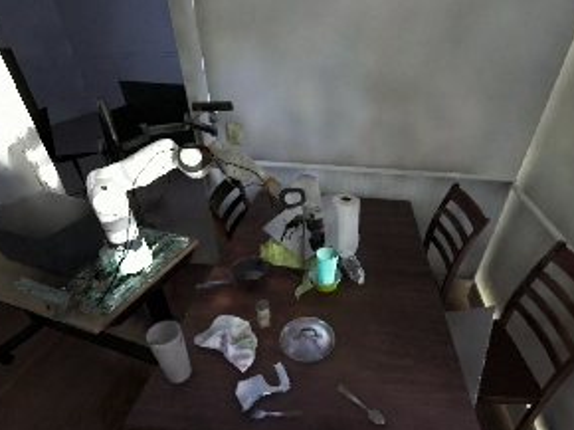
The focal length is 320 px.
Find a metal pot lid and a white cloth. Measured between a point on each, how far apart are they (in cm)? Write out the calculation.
Metal pot lid: pixel (309, 343), depth ≈ 110.1 cm
White cloth: pixel (230, 343), depth ≈ 104.1 cm
Offset in the image plane ≈ 25.9 cm
Depth offset = 110.1 − 104.1 = 6.0 cm
Distance = √(offset in the image plane² + depth offset²) = √(25.9² + 6.0²) = 26.6 cm
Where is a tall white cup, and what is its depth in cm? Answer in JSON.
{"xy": [163, 333], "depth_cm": 94.4}
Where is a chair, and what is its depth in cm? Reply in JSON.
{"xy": [511, 379], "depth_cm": 134.5}
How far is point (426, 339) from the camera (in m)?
1.141
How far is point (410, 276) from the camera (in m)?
1.423
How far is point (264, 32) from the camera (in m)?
1.592
